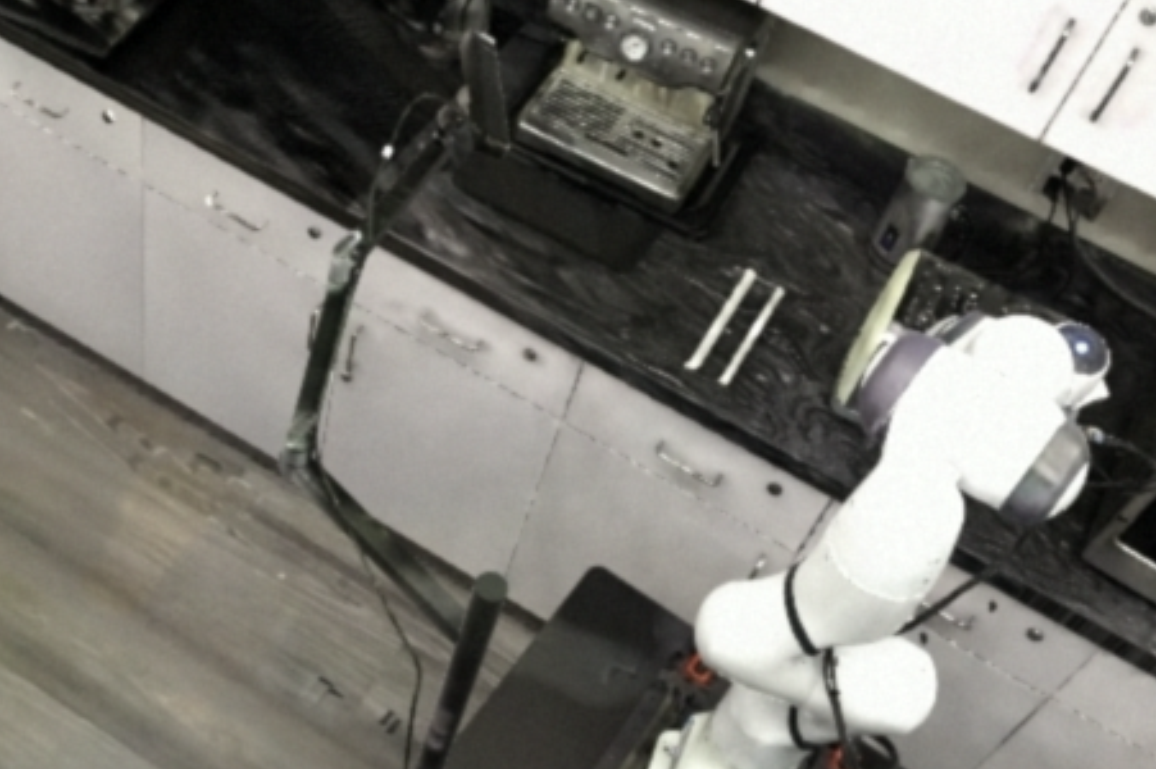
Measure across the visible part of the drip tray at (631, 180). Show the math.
True size: about 27.2 cm
Edge pixels: (520, 123), (673, 198)
Size in pixels = sqrt((673 - 520)^2 + (198 - 123)^2) = 170 px
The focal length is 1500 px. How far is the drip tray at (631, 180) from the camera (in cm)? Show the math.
Depth = focal length * true size / size in pixels = 1500 * 27.2 / 170 = 240.0 cm
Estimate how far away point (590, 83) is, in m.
2.465
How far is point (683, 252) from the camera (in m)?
2.365
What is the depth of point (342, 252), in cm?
159.9
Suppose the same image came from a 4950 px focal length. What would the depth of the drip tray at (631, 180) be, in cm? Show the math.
Depth = focal length * true size / size in pixels = 4950 * 27.2 / 170 = 792.0 cm
